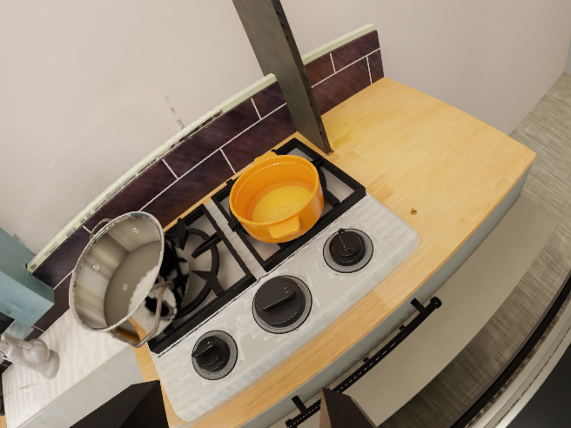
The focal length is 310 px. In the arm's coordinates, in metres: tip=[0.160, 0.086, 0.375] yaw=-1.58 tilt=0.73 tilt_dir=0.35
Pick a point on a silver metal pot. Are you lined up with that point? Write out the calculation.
Silver metal pot: at (151, 290)
Where the gripper would land if lowered vertically: (346, 418)
Gap right in the image ≈ -0.145 m
Gap up in the image ≈ 0.104 m
Image right, in the arm's axes = (cos(yaw), sin(yaw)) = (cos(-1.58), sin(-1.58)) = (-0.009, -1.000)
Image up, in the arm's axes = (-sin(yaw), cos(yaw)) = (1.000, -0.009)
Move = gap right × image right + gap up × image up = -0.145 × (-0.009, -1.000) + 0.104 × (1.000, -0.009) = (0.105, 0.144) m
Target = tip + move = (0.160, 0.086) + (0.105, 0.144) = (0.265, 0.230) m
Length of the move = √(0.105² + 0.144²) = 0.178 m
Lined up (within 0.02 m)? 0.178 ≥ 0.02, so no
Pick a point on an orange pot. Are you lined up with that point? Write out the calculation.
Orange pot: at (280, 195)
Where the gripper would land if lowered vertically: (346, 418)
Gap right in the image ≈ -0.039 m
Gap up in the image ≈ 0.227 m
Image right, in the arm's axes = (cos(yaw), sin(yaw)) = (cos(-1.58), sin(-1.58)) = (-0.009, -1.000)
Image up, in the arm's axes = (-sin(yaw), cos(yaw)) = (1.000, -0.009)
Move = gap right × image right + gap up × image up = -0.039 × (-0.009, -1.000) + 0.227 × (1.000, -0.009) = (0.227, 0.037) m
Target = tip + move = (0.160, 0.086) + (0.227, 0.037) = (0.387, 0.123) m
Length of the move = √(0.227² + 0.037²) = 0.230 m
Lined up (within 0.02 m)? 0.230 ≥ 0.02, so no
